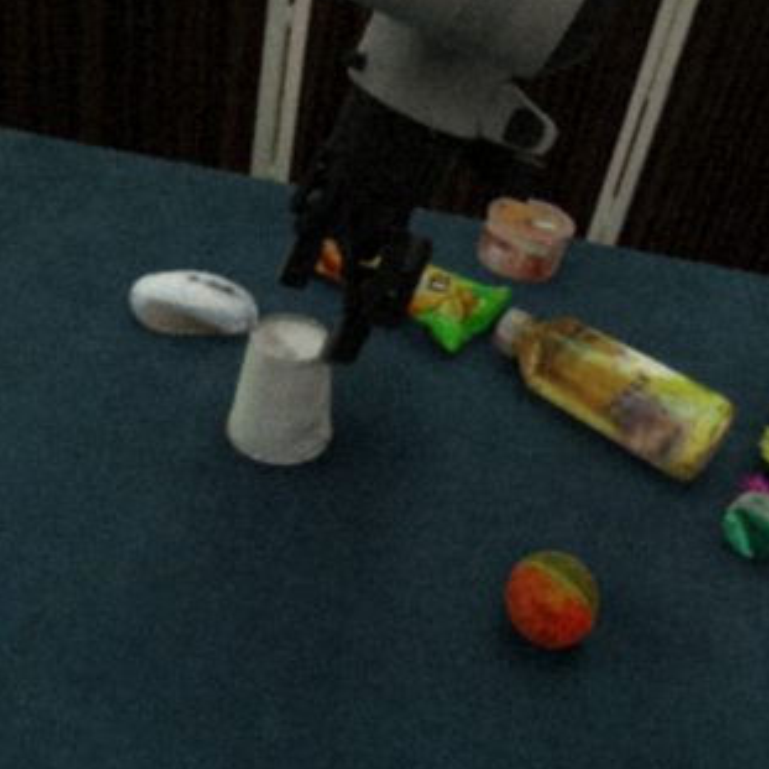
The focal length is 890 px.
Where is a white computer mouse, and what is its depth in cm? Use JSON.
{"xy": [179, 293], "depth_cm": 70.5}
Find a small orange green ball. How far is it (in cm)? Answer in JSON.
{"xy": [562, 602], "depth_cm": 49.2}
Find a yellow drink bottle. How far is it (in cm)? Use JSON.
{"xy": [552, 352], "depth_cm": 69.2}
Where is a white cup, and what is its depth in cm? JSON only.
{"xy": [275, 357], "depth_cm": 57.6}
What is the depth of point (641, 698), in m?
0.502
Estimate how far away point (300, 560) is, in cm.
54.5
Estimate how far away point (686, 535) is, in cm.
61.7
